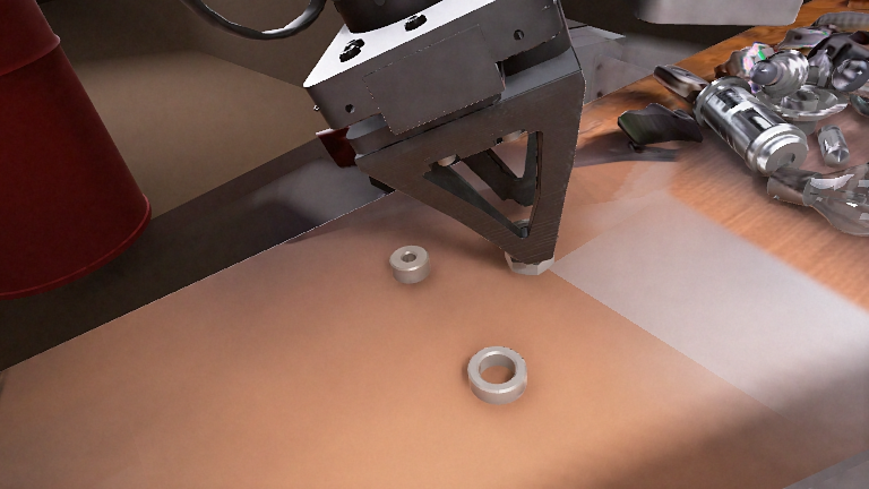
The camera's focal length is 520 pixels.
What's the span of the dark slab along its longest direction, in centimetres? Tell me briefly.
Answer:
Looks like 4cm.
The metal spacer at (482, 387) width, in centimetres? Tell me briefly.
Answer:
Somewhere near 2cm.
